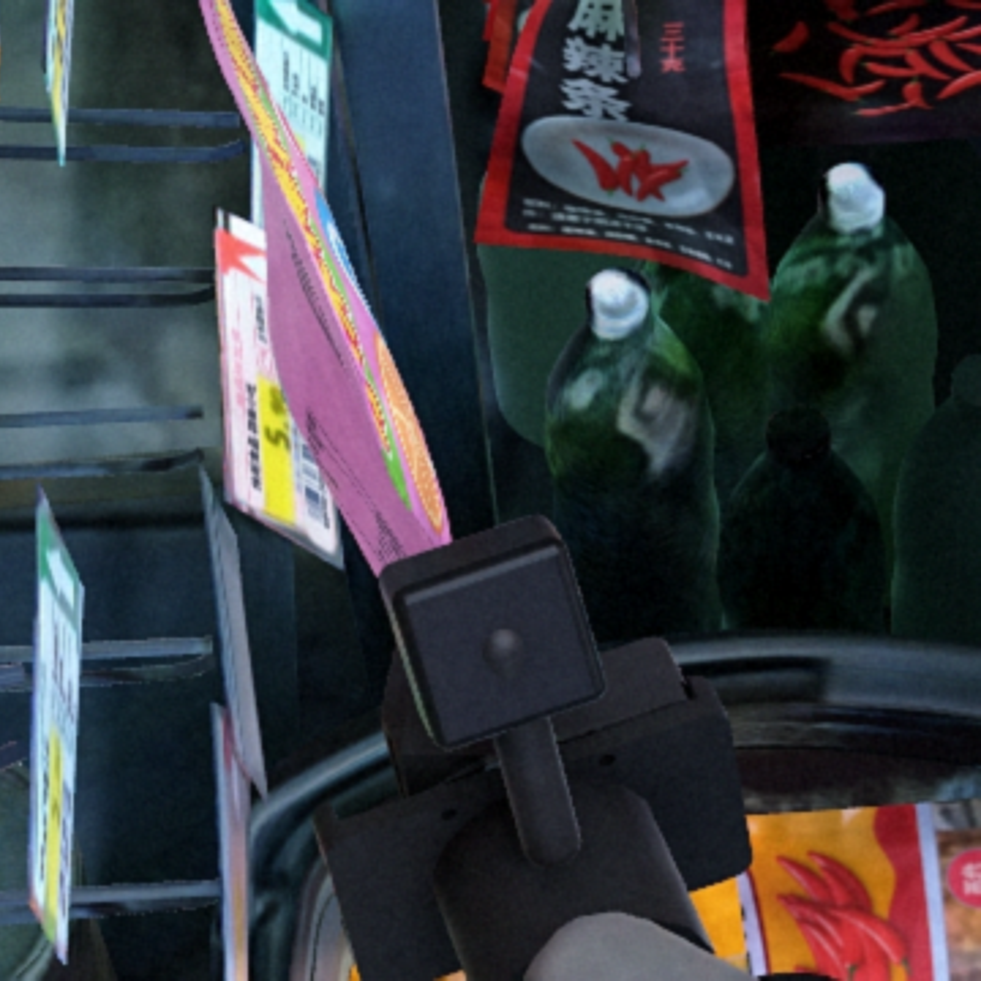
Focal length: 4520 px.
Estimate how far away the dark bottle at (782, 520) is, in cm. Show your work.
Physical size ≈ 5.9 cm
Opposite edges: (722, 520), (880, 520)
Apparent size = 880 - 722 = 158 px
Depth = focal length * physical size / apparent size = 4520 * 5.9 / 158 = 168.8 cm
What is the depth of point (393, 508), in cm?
114.0
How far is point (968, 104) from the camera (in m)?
1.611
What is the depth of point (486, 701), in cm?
102.9
